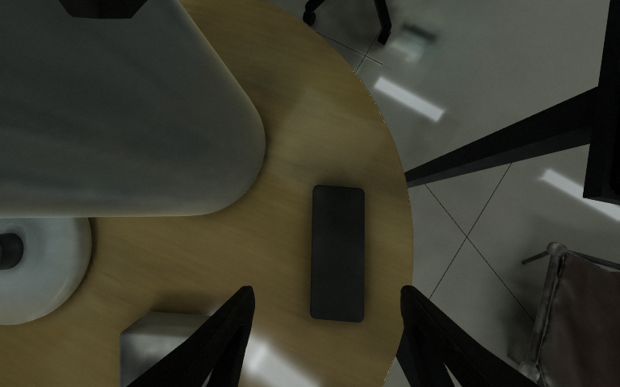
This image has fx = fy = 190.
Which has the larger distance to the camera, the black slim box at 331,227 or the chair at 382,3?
The chair is deeper.
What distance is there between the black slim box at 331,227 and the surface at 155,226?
Around 18.4cm, point to point.
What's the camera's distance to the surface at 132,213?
11.3cm or so.
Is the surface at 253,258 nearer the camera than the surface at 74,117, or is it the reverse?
The surface at 74,117 is nearer.
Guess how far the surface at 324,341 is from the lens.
Approximately 17.8cm.
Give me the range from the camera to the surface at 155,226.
Looks like 19.9cm.
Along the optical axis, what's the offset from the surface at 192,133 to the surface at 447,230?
73.4cm farther.
